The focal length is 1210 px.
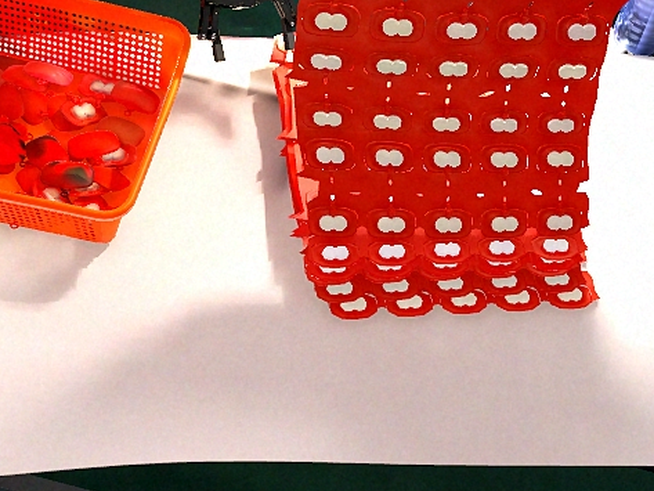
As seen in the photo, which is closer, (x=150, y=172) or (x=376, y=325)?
(x=376, y=325)

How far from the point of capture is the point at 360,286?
1247 millimetres

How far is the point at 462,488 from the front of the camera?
2032 mm

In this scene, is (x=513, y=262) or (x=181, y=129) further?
(x=181, y=129)

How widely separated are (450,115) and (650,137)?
15.26 inches

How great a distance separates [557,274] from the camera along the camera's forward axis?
126.8 cm

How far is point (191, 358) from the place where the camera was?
1.20m

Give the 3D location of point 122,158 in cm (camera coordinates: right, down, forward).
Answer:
(-22.0, -9.4, 132.1)

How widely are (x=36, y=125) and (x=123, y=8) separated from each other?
0.16 m

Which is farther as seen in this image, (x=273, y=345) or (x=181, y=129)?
(x=181, y=129)

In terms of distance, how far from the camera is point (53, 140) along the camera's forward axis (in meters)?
1.32

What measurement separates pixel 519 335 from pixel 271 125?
0.38 metres

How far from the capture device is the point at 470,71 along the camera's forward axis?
112.7cm

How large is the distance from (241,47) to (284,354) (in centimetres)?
42.9

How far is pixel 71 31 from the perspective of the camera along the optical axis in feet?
4.47

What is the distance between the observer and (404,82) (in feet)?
3.71

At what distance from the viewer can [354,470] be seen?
2.03m

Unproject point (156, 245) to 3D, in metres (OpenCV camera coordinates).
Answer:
(-0.177, 0.000, 1.274)

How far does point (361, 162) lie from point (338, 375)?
213mm

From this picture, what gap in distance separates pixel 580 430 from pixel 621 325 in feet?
0.47

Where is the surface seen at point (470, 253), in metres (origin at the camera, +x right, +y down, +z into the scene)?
(0.146, 0.008, 1.219)
